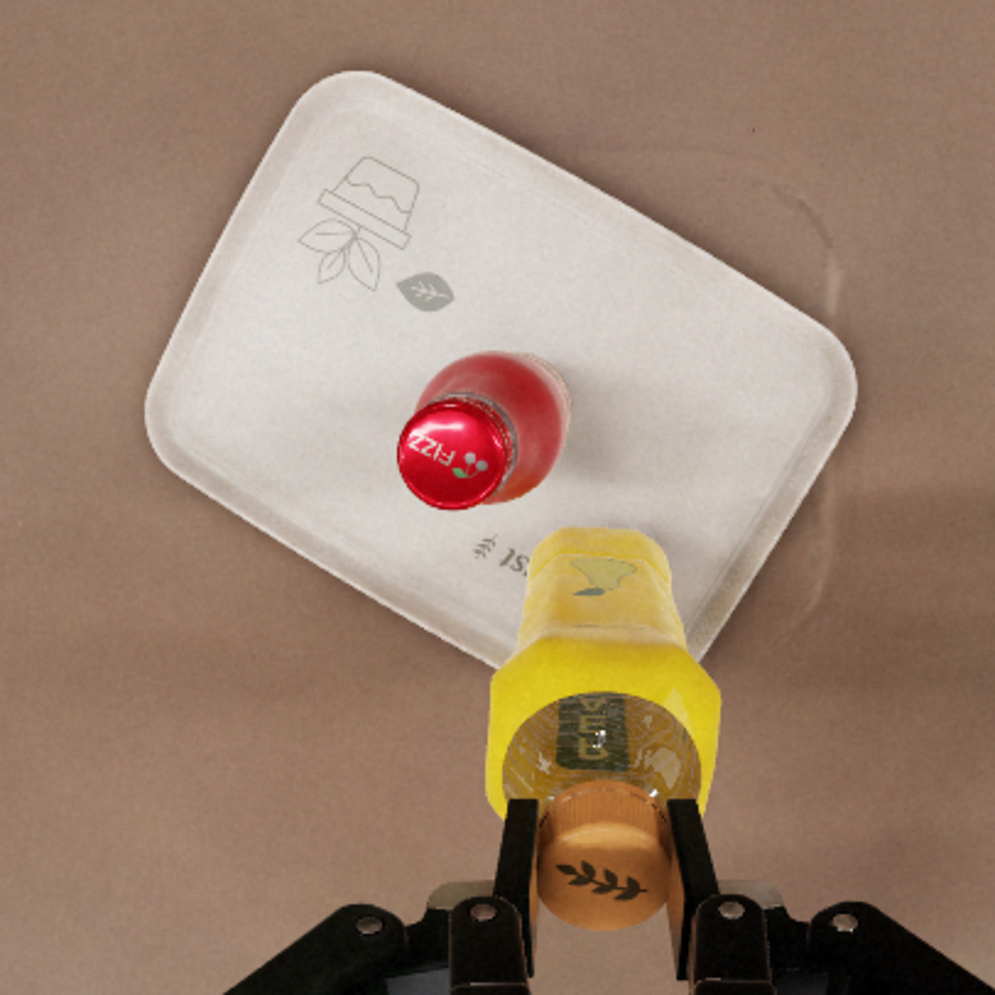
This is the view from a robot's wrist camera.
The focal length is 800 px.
Straight-line range from the fingertips to the yellow drink bottle at (650, 731): 29 millimetres.
